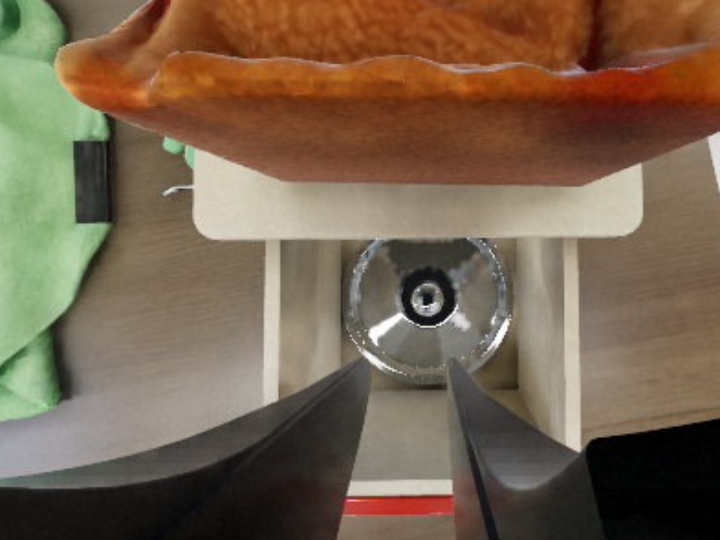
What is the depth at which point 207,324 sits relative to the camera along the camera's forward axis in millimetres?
262

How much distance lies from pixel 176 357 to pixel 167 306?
0.103 feet

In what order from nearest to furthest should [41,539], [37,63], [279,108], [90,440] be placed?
1. [41,539]
2. [279,108]
3. [37,63]
4. [90,440]

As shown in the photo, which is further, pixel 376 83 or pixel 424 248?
pixel 424 248

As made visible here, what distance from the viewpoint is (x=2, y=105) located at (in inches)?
10.00

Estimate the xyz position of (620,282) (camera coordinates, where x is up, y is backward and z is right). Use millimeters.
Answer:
(-8, -203, 161)

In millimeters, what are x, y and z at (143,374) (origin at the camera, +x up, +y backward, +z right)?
(-59, -273, -121)

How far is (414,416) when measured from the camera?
0.622 ft

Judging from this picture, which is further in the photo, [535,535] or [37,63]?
[37,63]

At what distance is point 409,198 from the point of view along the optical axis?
0.121 meters

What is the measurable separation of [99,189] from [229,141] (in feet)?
0.740

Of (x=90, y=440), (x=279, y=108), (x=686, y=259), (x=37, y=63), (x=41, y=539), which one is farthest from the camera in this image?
(x=90, y=440)

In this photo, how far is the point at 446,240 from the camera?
0.211 metres

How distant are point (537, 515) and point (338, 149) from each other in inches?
2.71

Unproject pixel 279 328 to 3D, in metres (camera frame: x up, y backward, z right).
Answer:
(-0.019, -0.148, -0.025)

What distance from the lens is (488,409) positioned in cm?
6.8

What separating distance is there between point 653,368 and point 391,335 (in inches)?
6.33

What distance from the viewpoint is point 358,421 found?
113 mm

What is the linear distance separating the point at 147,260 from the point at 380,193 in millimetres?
195

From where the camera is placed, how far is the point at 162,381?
27.1 centimetres

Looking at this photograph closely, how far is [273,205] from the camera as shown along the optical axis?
13.1 centimetres

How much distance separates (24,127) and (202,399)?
18.7 cm

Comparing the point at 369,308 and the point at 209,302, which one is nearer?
the point at 369,308
